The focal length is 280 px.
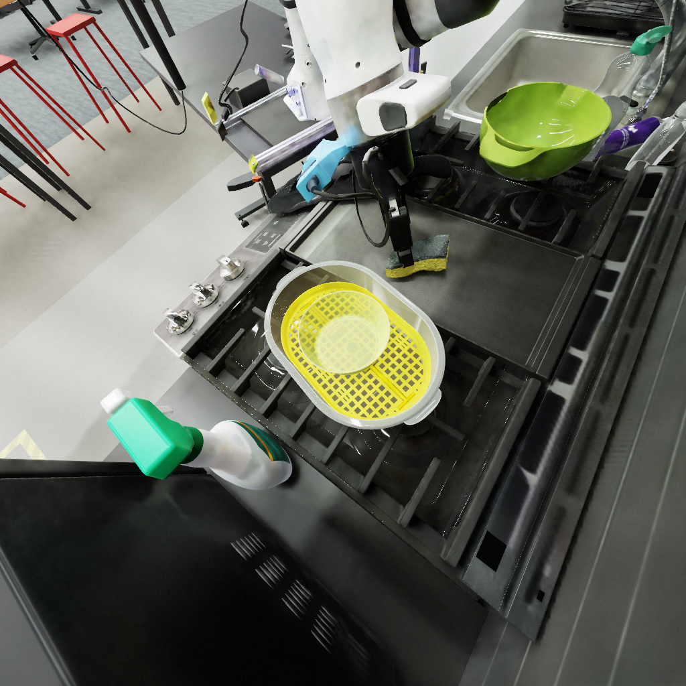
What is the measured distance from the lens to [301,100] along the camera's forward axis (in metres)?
0.783

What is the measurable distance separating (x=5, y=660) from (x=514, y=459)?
1.402ft

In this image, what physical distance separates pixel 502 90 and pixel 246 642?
153.3 cm

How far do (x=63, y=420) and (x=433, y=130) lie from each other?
6.960ft

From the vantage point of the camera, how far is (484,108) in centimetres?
94.9

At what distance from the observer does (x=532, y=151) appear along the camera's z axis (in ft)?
1.381

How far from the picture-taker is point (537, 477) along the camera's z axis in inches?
12.70

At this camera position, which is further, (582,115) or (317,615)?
(582,115)

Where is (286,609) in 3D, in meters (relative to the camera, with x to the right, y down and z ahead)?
(-0.057, 0.270, 0.282)

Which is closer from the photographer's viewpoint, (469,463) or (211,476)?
(469,463)

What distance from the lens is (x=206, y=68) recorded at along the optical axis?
1.076m

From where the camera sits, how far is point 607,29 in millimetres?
887

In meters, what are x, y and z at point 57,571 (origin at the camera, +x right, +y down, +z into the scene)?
(-0.176, 0.141, 0.172)

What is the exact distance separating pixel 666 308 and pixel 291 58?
1348mm

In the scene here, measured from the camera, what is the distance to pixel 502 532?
1.007 ft

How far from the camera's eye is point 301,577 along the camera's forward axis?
0.355 m

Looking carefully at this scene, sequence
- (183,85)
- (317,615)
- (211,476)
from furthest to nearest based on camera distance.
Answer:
1. (183,85)
2. (211,476)
3. (317,615)
